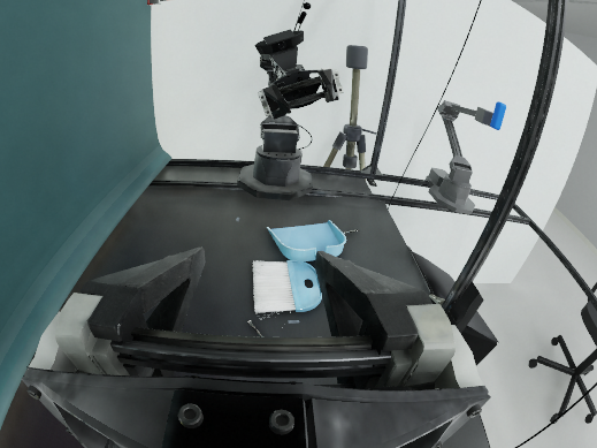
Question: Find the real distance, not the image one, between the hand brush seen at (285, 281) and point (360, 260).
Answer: Close to 17.5 cm.

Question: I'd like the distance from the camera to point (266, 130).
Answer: Looks like 72.1 cm.

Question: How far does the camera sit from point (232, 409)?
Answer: Point (232, 409) sits about 4.7 cm away.

